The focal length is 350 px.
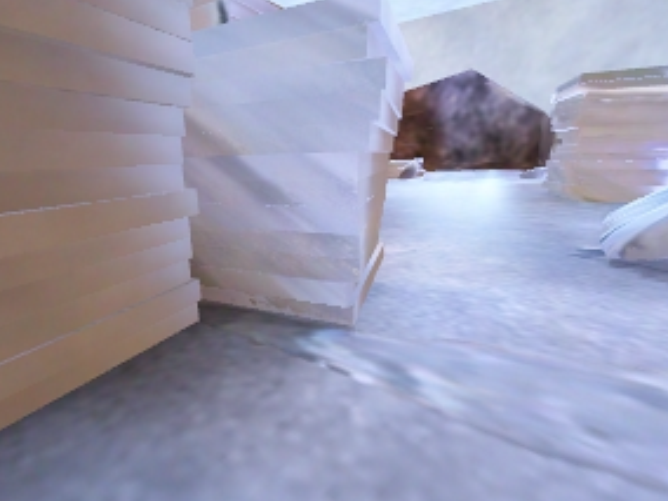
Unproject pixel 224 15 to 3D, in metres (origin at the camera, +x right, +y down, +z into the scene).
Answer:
(-0.080, -0.155, 0.225)

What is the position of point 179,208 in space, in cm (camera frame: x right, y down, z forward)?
(-5.8, -1.5, 11.6)

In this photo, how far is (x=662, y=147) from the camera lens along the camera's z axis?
0.468 m

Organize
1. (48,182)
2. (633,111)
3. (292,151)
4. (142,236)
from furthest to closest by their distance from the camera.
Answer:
(633,111)
(292,151)
(142,236)
(48,182)

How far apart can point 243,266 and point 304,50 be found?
0.282ft

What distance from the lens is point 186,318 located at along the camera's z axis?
0.441 feet

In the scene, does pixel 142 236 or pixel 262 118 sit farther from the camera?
pixel 262 118

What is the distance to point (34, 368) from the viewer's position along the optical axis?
0.081m

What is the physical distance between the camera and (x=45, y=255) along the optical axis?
8.1 centimetres

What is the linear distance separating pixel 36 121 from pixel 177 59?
0.149 feet

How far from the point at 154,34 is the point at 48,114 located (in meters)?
0.038

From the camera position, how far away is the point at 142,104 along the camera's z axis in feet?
0.327

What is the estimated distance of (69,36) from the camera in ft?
0.238

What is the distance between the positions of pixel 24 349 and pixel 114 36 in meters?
0.085

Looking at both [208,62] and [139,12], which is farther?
[208,62]

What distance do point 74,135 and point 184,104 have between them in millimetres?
40

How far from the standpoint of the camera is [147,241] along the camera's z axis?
0.363 feet

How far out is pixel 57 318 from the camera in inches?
3.44

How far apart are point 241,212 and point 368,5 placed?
3.24 inches

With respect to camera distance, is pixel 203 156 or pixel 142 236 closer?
pixel 142 236

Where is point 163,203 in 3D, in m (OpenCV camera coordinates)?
(-0.061, -0.016, 0.109)

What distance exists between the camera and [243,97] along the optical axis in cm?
13.3

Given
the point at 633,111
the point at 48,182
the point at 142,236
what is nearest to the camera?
the point at 48,182
